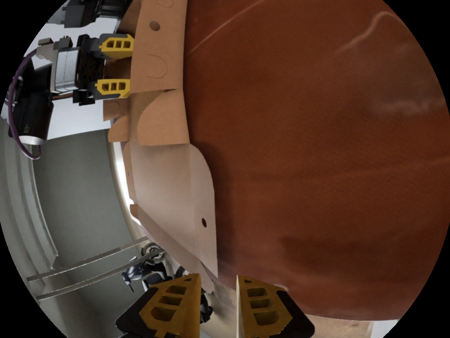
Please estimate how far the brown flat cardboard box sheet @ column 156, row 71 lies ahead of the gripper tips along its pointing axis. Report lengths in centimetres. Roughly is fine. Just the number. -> 3
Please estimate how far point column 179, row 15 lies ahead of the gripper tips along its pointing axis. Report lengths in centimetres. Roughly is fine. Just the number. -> 4
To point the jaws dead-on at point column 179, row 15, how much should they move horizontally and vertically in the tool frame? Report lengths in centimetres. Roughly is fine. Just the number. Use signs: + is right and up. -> (-4, 22)
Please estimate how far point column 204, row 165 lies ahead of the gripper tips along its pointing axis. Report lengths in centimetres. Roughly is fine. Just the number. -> 3
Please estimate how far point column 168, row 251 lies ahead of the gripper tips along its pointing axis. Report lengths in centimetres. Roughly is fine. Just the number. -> 10
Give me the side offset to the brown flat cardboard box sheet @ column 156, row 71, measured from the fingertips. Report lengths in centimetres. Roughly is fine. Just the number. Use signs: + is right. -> -5
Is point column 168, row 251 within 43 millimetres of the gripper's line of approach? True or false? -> false
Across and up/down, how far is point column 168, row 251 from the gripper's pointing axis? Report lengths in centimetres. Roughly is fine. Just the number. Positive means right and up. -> (-8, -6)
